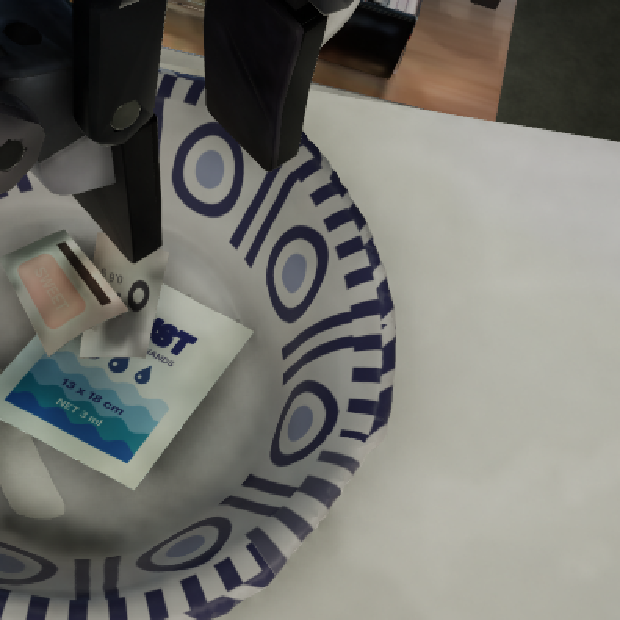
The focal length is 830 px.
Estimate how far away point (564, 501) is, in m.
0.228
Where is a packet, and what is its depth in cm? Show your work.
Location: (49, 282)
Edge pixels: (23, 307), (97, 269)
Span in pixels = √((97 - 23)² + (307 - 269)²) = 83 px
Real span ≈ 2.2 cm
Depth = focal length × real span / span in pixels = 830 × 2.2 / 83 = 22.0 cm
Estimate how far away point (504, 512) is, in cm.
22.6
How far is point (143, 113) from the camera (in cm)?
11.6
